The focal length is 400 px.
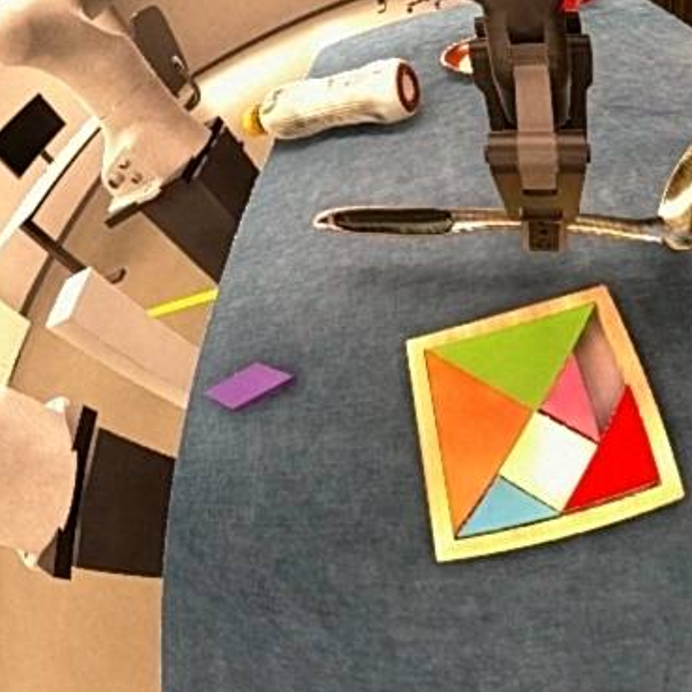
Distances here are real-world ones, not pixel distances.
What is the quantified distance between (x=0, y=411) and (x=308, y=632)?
31.9cm

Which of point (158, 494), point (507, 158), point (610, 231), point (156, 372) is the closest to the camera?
point (507, 158)

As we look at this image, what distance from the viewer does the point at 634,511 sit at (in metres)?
0.13

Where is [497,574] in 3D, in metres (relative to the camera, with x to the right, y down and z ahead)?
(0.065, 0.105, 0.151)

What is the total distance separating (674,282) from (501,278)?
105 mm

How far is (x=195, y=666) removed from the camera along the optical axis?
0.611 feet

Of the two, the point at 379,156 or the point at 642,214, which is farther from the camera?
the point at 379,156

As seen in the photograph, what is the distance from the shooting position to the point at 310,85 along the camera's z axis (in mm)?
351

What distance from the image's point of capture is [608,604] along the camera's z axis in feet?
0.40

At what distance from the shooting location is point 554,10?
61 millimetres

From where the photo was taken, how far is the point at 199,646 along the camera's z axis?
0.19 m

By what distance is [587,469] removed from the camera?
0.479 feet

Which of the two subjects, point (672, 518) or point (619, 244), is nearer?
point (672, 518)

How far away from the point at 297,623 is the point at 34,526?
0.891ft

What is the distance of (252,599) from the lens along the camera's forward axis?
19.5 centimetres

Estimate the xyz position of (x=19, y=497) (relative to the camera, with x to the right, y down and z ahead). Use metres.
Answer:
(-0.289, 0.133, 0.252)

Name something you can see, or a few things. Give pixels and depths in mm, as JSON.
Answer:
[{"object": "tangram board", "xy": [619, 364], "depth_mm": 162}]

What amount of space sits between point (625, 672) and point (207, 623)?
22.8 centimetres
